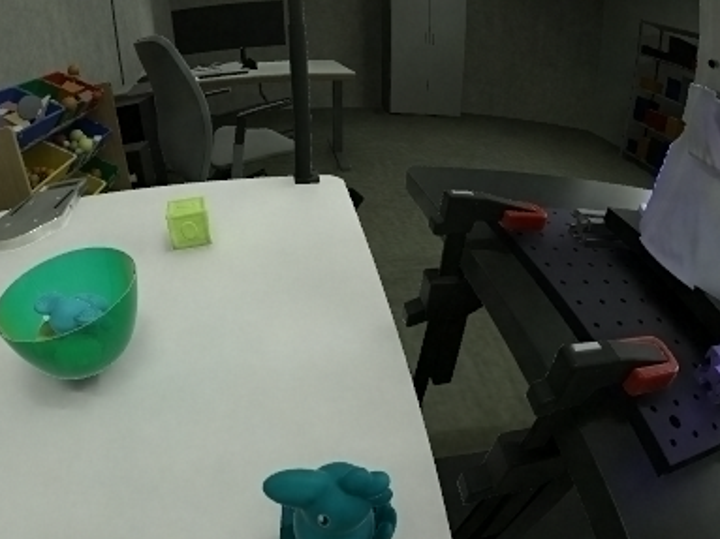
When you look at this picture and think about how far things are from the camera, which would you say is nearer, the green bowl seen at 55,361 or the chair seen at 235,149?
green bowl

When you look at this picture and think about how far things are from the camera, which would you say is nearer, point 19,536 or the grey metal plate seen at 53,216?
point 19,536

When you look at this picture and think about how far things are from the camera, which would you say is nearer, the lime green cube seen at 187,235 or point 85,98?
lime green cube seen at 187,235

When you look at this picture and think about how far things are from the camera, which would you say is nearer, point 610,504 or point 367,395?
point 610,504

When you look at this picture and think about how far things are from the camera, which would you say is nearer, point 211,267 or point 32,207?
point 211,267

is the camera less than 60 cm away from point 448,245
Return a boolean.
true

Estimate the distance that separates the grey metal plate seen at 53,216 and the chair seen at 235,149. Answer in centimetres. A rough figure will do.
119

